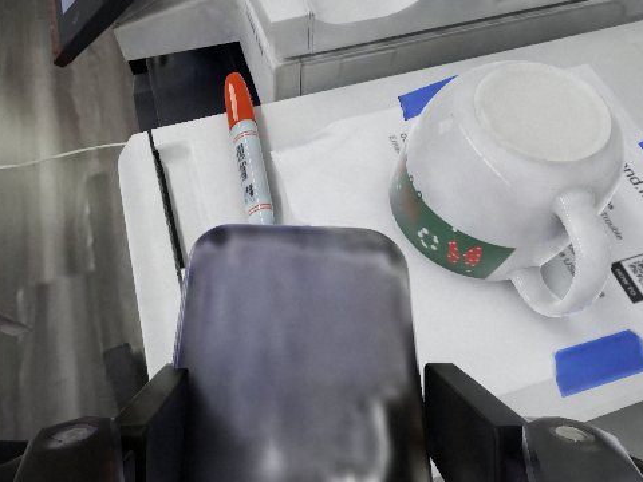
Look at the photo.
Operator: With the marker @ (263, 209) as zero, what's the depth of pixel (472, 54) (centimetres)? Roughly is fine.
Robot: 12 cm
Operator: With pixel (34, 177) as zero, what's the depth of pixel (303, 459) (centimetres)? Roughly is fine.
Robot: -134 cm
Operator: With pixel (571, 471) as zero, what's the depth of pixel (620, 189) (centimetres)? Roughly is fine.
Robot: 27 cm
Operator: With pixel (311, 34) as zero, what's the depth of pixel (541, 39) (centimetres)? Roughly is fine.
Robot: 9 cm
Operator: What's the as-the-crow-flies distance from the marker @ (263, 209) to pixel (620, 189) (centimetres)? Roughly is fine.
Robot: 26 cm
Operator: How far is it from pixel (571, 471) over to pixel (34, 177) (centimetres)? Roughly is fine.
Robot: 174 cm
